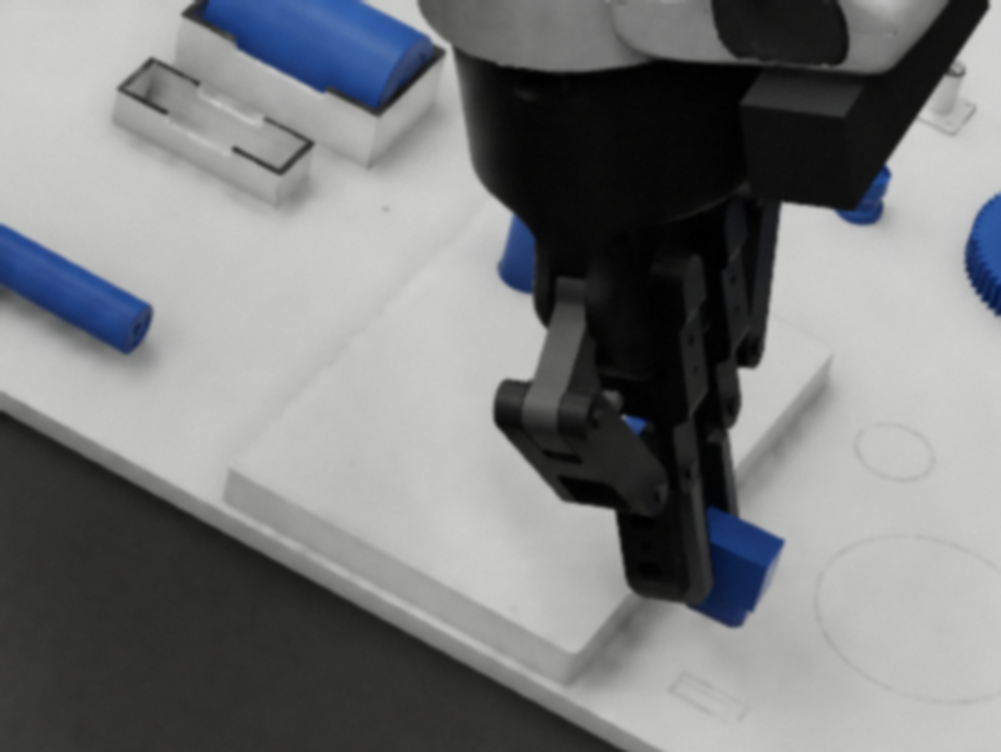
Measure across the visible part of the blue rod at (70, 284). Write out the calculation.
True size ≈ 1.5 cm
Edges: (54, 314), (80, 266)
Size in the image = √((80 - 54)² + (314 - 266)²) = 55 px
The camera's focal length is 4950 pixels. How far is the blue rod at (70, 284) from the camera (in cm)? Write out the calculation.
Depth = focal length × true size / size in the image = 4950 × 1.5 / 55 = 135.0 cm
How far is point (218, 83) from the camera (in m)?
1.40
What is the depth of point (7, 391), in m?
1.30
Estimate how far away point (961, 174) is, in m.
1.45
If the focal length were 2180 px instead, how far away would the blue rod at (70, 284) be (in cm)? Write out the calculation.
Depth = focal length × true size / size in the image = 2180 × 1.5 / 55 = 59.5 cm
